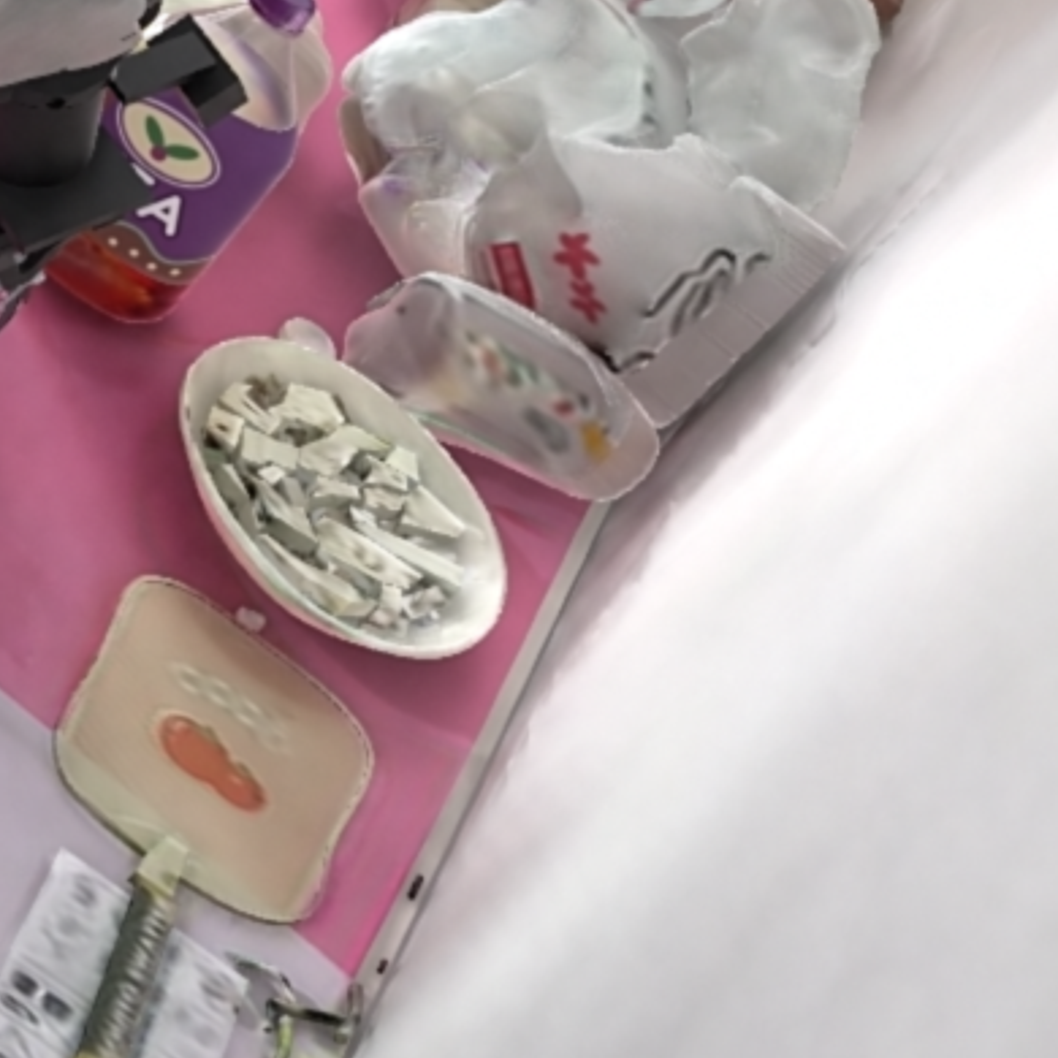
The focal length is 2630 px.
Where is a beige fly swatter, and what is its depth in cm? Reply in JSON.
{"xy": [215, 709], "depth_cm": 124.3}
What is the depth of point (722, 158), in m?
1.576
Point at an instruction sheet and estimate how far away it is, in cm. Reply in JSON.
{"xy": [33, 983], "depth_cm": 105.6}
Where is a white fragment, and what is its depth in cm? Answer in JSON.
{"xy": [318, 454], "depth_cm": 138.1}
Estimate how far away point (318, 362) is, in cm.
143.3
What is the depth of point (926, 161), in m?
1.632
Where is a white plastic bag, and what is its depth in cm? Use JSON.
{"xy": [647, 204], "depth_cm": 154.1}
